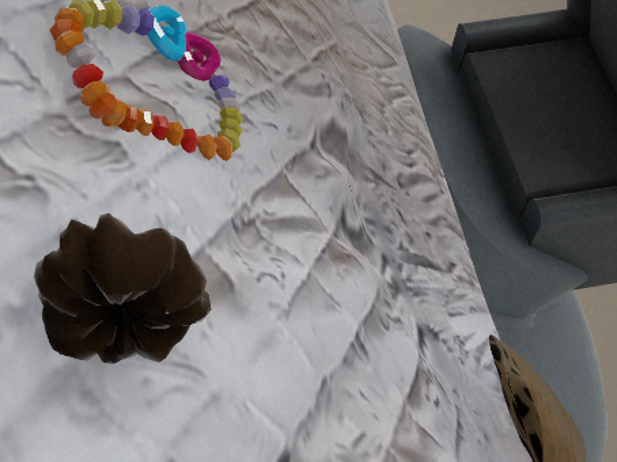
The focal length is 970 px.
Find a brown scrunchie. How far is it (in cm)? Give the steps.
Position in the image: (116, 299)
Edges: (42, 302), (205, 276)
Span in pixels = √((205 − 42)² + (302 − 276)²) = 165 px
Real span ≈ 4.0 cm
Depth = focal length × real span ÷ span in pixels = 970 × 4.0 ÷ 165 = 23.5 cm
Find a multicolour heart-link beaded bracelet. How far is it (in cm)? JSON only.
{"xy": [65, 33], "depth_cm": 29.9}
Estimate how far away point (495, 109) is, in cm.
80.4
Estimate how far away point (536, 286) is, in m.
0.79
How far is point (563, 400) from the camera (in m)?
0.85
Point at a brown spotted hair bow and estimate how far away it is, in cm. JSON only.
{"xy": [555, 459], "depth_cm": 33.1}
